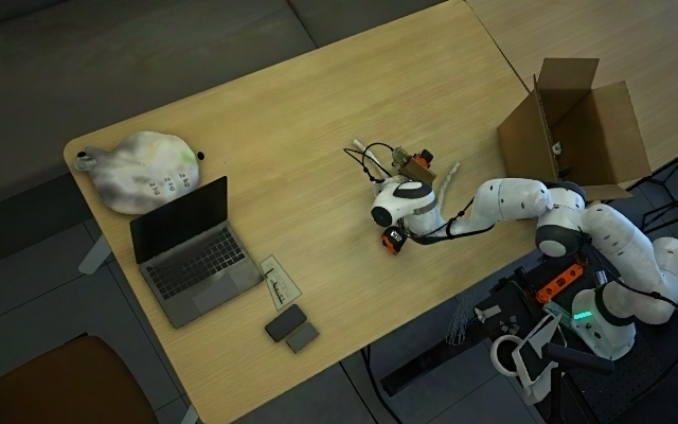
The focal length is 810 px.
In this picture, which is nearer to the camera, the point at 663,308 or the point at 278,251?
the point at 663,308

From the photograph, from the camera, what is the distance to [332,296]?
2317 millimetres

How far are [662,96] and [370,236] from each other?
131.6cm

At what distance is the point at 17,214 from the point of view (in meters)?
2.85

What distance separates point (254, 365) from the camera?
2181 millimetres

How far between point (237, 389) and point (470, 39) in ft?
4.80

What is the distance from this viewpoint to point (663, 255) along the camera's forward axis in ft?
7.00

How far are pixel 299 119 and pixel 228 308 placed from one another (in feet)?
2.14

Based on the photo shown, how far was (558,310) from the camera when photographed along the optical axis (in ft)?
7.96

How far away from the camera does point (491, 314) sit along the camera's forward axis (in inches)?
94.57

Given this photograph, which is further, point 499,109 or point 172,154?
point 499,109

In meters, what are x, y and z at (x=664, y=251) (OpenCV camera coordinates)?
(0.866, 0.106, 2.140)

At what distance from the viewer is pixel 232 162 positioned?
7.841ft

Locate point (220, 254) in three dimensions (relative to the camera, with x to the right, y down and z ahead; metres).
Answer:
(-0.331, 0.120, 2.260)

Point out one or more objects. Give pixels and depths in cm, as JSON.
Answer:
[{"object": "phone", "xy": [287, 325], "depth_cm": 223.6}, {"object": "brown cardboard box", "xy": [567, 100], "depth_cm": 257.2}, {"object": "laptop", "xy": [193, 281], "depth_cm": 221.0}, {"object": "whitish bag", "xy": [140, 175], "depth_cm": 224.4}]

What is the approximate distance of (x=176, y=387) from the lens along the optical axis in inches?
123.01

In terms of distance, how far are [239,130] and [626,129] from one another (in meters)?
1.17

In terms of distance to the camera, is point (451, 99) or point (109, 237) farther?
point (451, 99)
